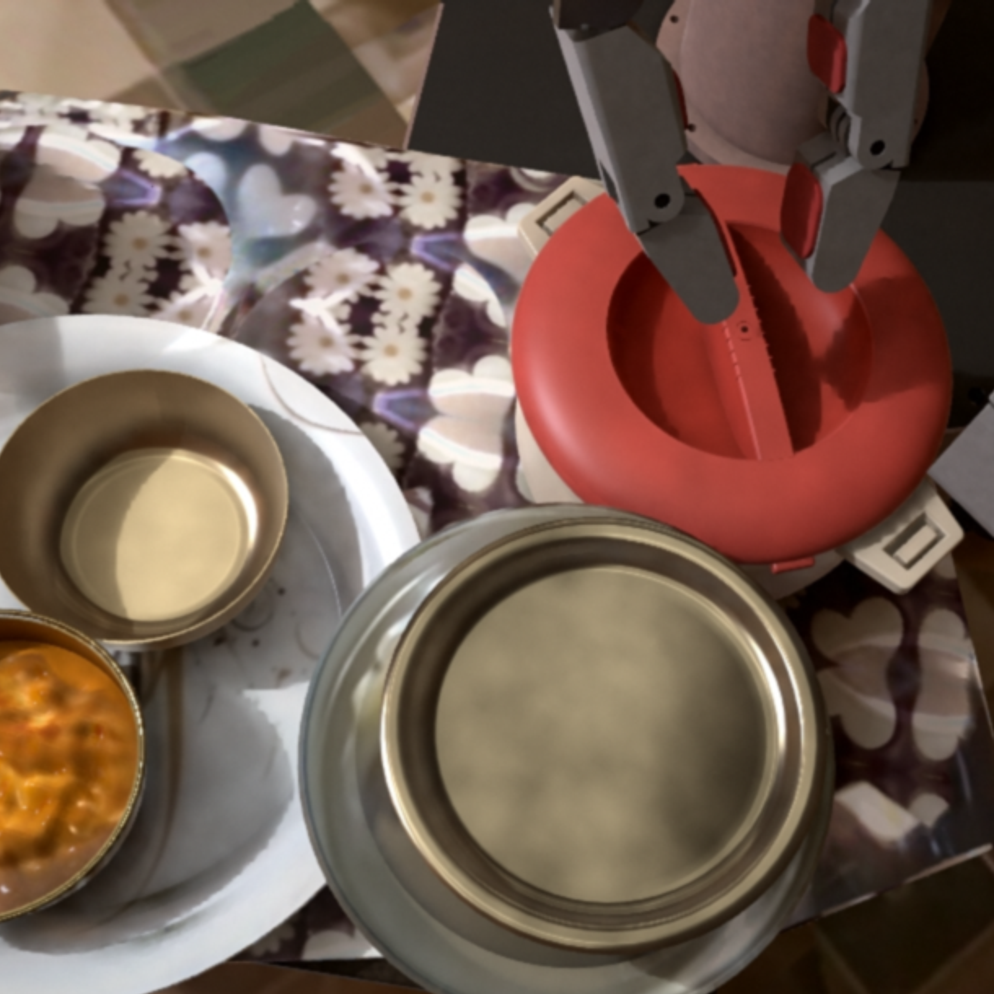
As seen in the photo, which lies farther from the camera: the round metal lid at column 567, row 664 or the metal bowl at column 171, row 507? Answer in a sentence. Between the round metal lid at column 567, row 664 and the metal bowl at column 171, row 507, the object deeper in the scene is the metal bowl.
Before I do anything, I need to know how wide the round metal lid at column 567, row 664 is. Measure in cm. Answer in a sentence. Width-wise, the round metal lid at column 567, row 664 comes in at 15.0 cm.
